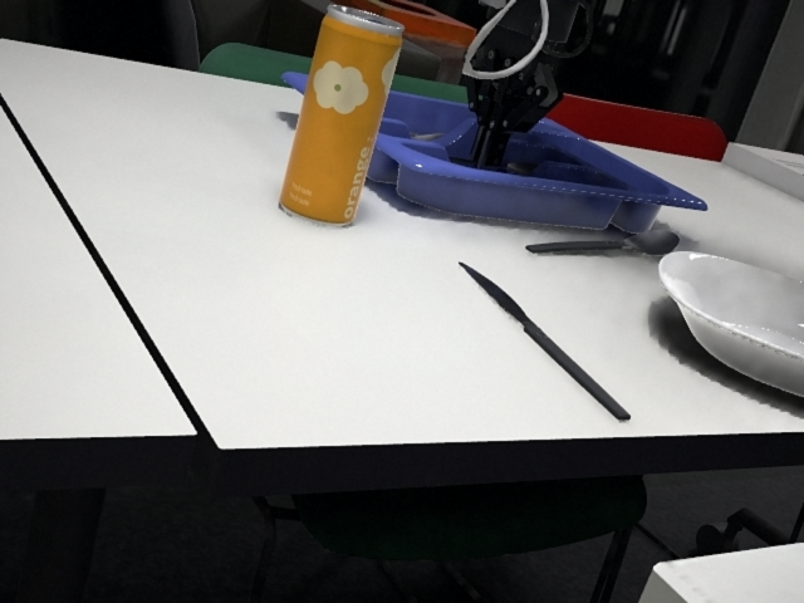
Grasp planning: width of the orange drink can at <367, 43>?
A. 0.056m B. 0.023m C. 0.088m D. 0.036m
A
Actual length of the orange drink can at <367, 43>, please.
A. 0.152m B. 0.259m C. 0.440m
A
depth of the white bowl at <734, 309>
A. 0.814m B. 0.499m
A
